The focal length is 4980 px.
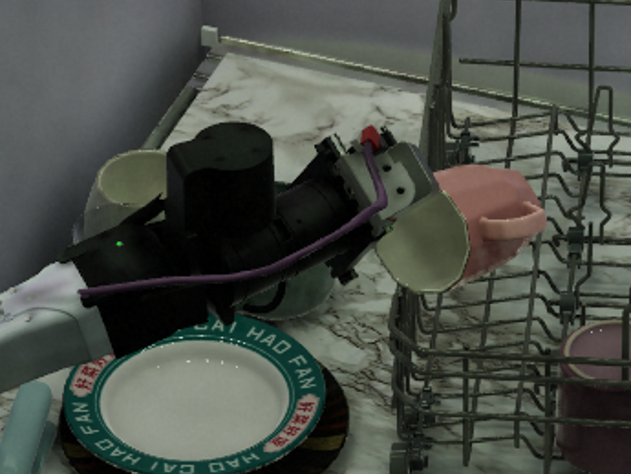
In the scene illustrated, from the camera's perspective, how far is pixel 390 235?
11.862 ft

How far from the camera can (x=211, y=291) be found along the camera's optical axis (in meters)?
3.476

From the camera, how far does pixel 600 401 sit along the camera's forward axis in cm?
374.8

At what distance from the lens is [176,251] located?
346.6 cm

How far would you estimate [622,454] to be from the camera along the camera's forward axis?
3.775m

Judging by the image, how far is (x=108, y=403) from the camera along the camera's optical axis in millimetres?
3893

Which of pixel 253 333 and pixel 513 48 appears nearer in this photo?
pixel 253 333

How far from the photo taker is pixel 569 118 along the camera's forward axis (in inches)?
162.29

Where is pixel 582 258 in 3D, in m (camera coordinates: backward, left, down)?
(-4.060, -0.217, 0.018)

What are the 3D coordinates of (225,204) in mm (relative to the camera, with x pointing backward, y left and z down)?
(-3421, 62, -23)

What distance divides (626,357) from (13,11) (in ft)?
1.981

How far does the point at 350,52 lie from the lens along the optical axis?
431.2 cm

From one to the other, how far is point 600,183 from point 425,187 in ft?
1.827

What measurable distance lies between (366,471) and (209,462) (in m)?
0.128

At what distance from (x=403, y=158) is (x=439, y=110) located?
0.593 metres

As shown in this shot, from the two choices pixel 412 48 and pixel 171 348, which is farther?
pixel 412 48
